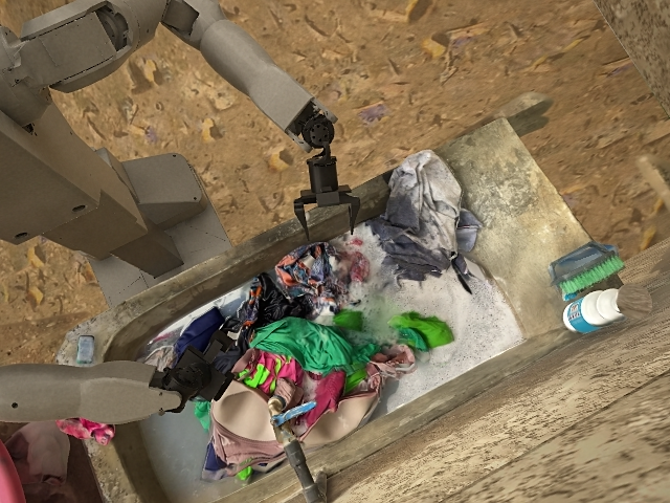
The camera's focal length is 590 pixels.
Say how far the lime green garment seen at (x=440, y=344) is from the grey garment seen at (x=441, y=192). A rough figure will do.
Answer:
About 0.4 m
Please report the distance between the lens and the grey garment seen at (x=441, y=192). A rough figure will do.
Answer:
About 1.4 m
Tell me the distance from the camera to the grey pipe seen at (x=317, y=489). A rough figure will do.
Answer:
About 1.0 m
Which has the lower depth value, the surface at (x=127, y=271) or the emerald green garment seen at (x=322, y=352)?
Answer:
The emerald green garment seen at (x=322, y=352)
Q: distance between the emerald green garment seen at (x=322, y=352) and the grey pipe seen at (x=317, y=489)? A rough figure will do.
Answer:
About 0.4 m
Find the distance between the lime green garment seen at (x=440, y=344) and the camera. A rough figure will do.
Answer:
About 1.4 m
